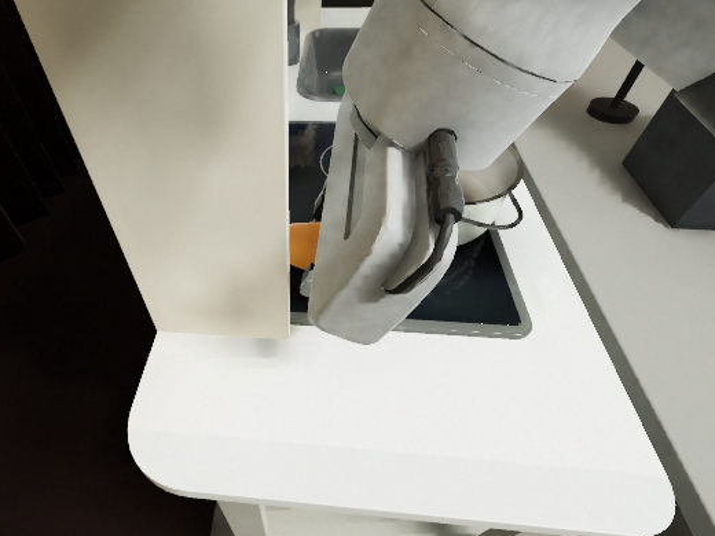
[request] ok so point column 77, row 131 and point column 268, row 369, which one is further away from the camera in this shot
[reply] Point column 268, row 369, I'd say.
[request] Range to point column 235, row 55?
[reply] Around 14.1cm.
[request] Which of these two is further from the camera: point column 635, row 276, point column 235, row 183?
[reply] Point column 635, row 276, by depth.
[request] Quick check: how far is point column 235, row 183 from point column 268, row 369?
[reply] Best guess: 12.6cm.
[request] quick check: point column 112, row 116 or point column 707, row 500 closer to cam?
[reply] Point column 112, row 116 is nearer.
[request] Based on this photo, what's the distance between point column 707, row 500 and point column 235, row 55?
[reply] Roughly 44.5cm.
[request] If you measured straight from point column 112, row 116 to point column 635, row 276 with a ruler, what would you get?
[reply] Roughly 54.7cm in a straight line.
